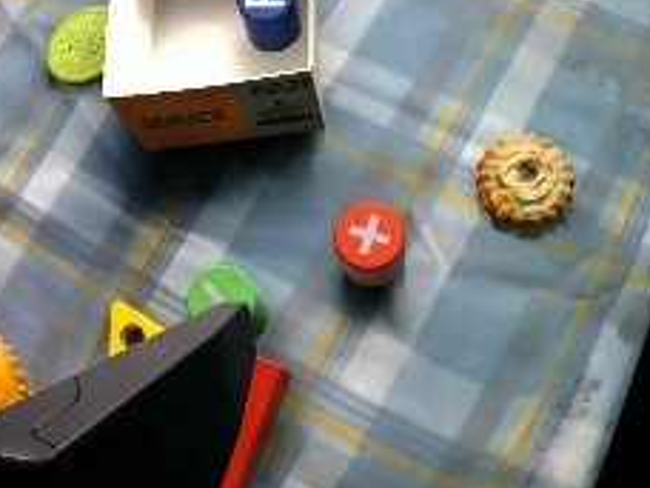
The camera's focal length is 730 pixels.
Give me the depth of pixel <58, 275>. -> 0.326 meters
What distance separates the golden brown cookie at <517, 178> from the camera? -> 0.305 meters
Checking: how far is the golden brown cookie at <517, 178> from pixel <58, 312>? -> 0.215 meters
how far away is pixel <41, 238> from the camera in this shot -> 0.332 meters
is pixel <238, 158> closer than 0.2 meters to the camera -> No
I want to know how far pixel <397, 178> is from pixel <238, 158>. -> 0.074 meters
